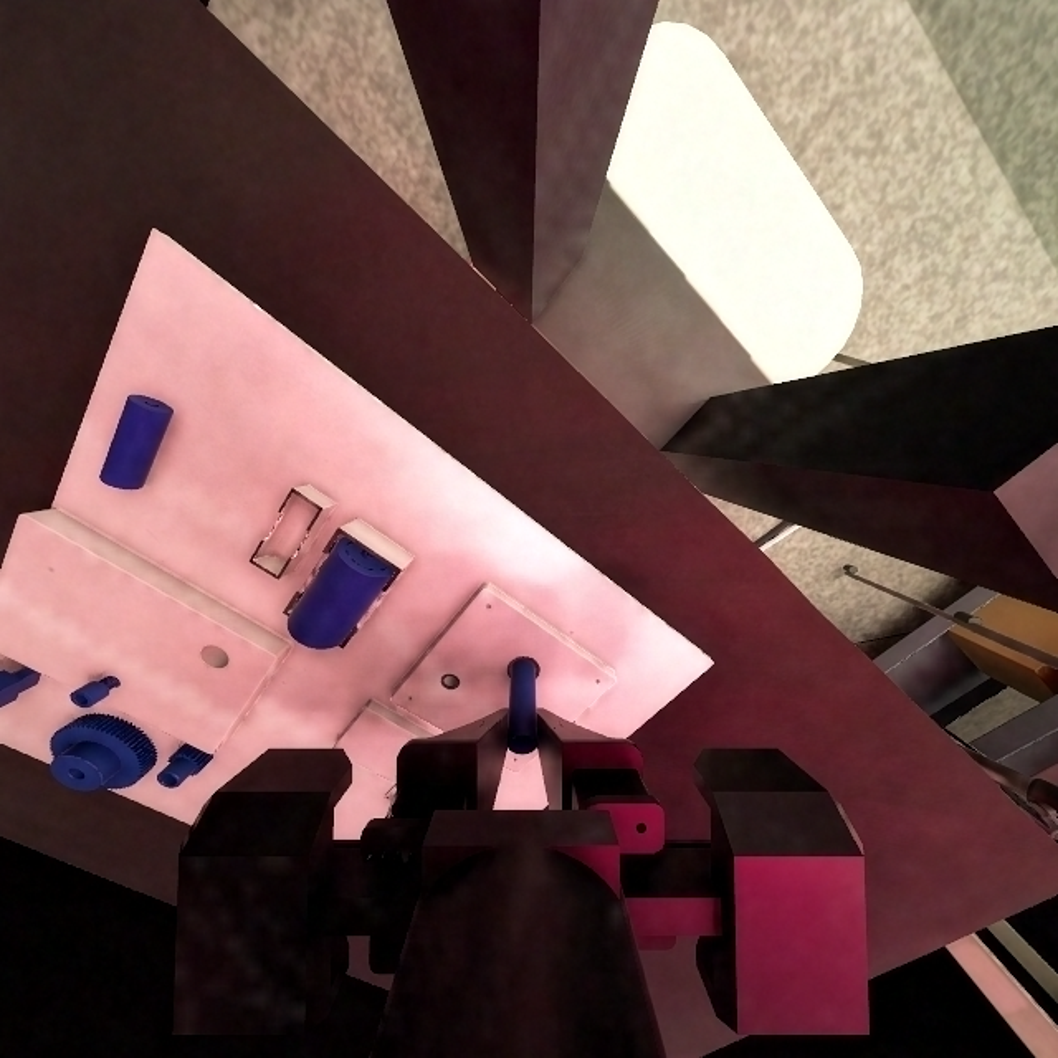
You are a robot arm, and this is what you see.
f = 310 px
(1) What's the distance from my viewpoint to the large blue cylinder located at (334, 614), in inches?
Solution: Around 6.4 in.
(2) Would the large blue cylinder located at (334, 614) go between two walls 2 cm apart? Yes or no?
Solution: No.
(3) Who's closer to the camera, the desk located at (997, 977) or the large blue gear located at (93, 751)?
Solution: The large blue gear.
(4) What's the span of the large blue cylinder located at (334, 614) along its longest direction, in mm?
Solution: Around 62 mm.
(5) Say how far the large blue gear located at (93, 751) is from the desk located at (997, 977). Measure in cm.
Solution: Around 174.1 cm.
